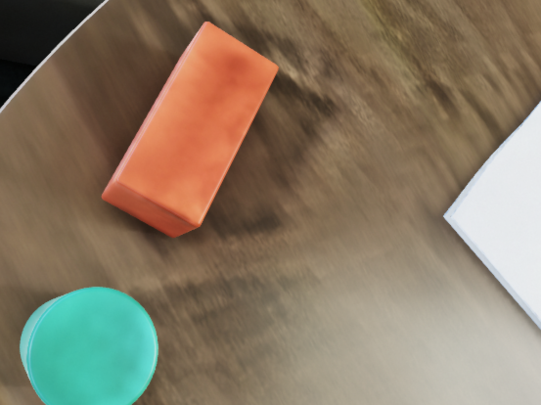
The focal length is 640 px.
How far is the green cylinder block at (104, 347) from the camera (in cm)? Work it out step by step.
Actual span ≈ 2.8 cm
Endpoints: (29, 378), (154, 328)
Span in pixels = sqrt((154 - 29)^2 + (378 - 328)^2) = 135 px
Distance from the camera = focal length * actual span / span in pixels = 640 * 2.8 / 135 = 13.3 cm
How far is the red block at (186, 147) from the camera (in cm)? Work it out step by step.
Actual span ≈ 6.5 cm
Endpoints: (144, 222), (245, 45)
Span in pixels = sqrt((245 - 144)^2 + (222 - 45)^2) = 204 px
Distance from the camera = focal length * actual span / span in pixels = 640 * 6.5 / 204 = 20.4 cm
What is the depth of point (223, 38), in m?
0.202
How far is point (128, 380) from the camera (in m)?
0.141
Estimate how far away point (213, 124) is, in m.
0.194
